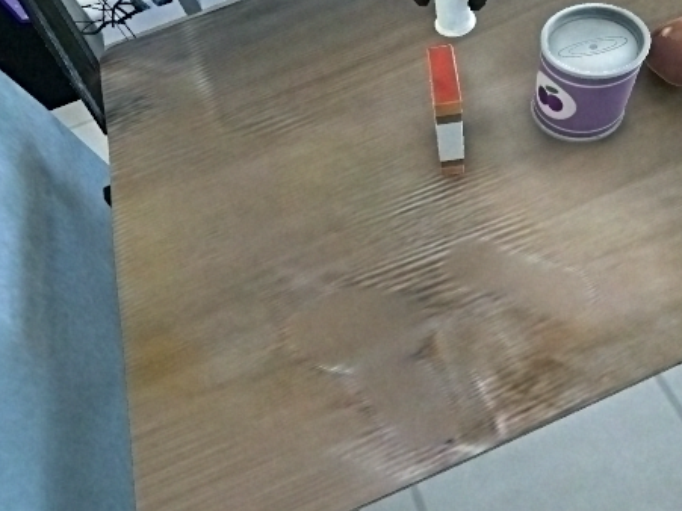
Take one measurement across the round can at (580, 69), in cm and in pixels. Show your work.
True size ~ 6.1 cm
Opposite edges: (540, 54), (632, 89)
Size in the image = sqrt((632 - 540)**2 + (89 - 54)**2) = 98 px
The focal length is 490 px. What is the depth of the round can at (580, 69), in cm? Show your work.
Depth = focal length * true size / size in the image = 490 * 6.1 / 98 = 30.5 cm
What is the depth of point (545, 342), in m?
0.273
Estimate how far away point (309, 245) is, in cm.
32.5
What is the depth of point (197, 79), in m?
0.423
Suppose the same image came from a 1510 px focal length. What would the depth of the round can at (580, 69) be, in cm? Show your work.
Depth = focal length * true size / size in the image = 1510 * 6.1 / 98 = 94.0 cm
